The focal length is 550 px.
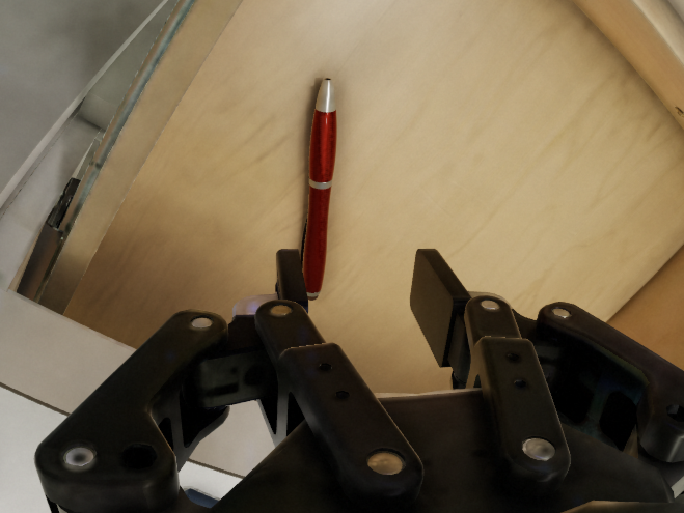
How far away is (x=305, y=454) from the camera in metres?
0.088

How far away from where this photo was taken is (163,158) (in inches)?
10.68

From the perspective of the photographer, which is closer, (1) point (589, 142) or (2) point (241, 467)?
(2) point (241, 467)

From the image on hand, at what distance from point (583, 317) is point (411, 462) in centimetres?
7.4

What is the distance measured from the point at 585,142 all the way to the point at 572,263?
0.092m

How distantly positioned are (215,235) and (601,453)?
25.2 centimetres

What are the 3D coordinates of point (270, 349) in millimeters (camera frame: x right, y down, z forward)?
(-15, 20, 115)

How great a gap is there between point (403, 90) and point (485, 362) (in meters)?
0.191

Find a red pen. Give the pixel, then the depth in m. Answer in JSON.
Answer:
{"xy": [329, 133], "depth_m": 0.261}

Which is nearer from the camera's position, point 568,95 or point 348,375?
point 348,375

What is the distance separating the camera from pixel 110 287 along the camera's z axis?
0.319 metres

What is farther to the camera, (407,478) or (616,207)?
(616,207)

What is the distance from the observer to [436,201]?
0.310 m

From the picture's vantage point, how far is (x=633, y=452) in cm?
10.0

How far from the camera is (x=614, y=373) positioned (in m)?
0.115

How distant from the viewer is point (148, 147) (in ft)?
0.591

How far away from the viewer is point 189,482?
18.0 cm

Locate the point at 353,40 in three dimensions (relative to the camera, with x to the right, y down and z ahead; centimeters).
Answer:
(0.7, -10.3, 24.7)
